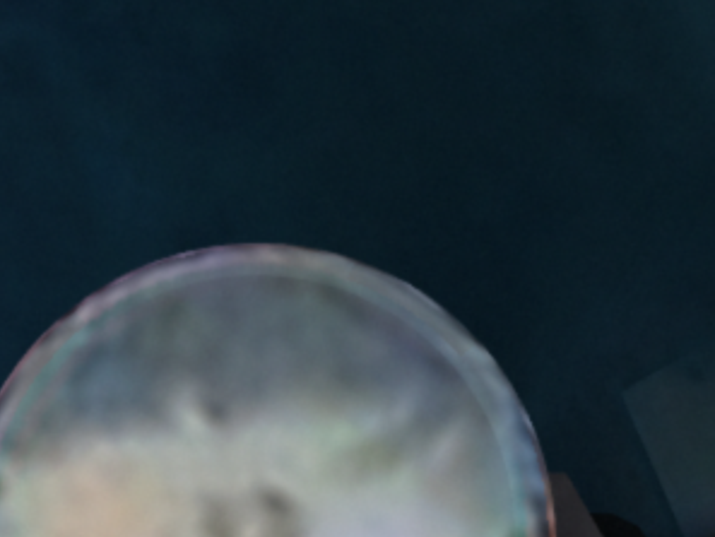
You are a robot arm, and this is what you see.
true distance the spot at pixel (229, 254) to the spot at pixel (547, 148)	17.6 cm
the spot at pixel (229, 254) range from camera	15.8 cm
the spot at pixel (54, 246) depth from viewpoint	31.7 cm
the spot at pixel (682, 398) z-depth	31.5 cm
the spot at pixel (547, 148) z-depth	32.5 cm
